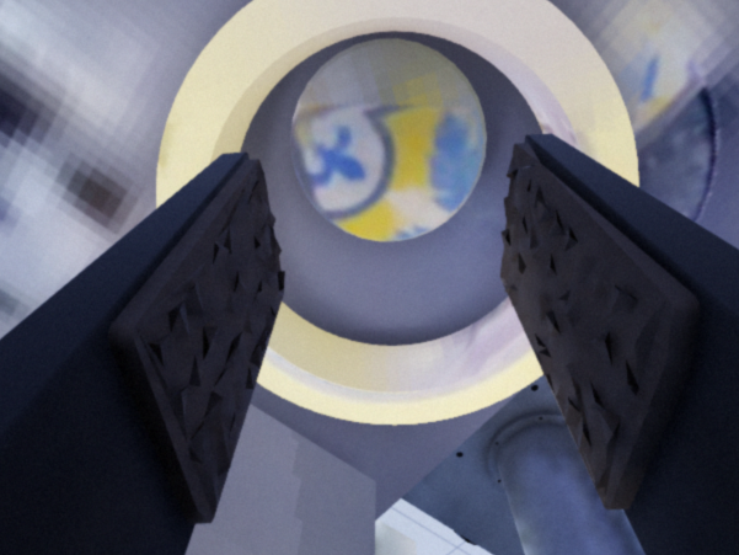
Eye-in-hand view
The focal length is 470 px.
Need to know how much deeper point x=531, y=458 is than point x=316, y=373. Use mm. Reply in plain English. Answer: About 628 mm.
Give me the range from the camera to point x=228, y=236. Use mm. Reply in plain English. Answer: It's roughly 55 mm from the lens.
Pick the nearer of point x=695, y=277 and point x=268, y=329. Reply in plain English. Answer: Point x=695, y=277, it seems.
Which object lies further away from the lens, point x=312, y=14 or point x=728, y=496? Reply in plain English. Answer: Point x=312, y=14, it's more distant.
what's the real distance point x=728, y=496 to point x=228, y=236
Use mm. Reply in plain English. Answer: It's about 51 mm.
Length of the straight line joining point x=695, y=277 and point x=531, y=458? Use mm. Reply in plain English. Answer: ~801 mm
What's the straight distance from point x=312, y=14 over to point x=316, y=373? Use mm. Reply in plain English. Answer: Looks like 77 mm.
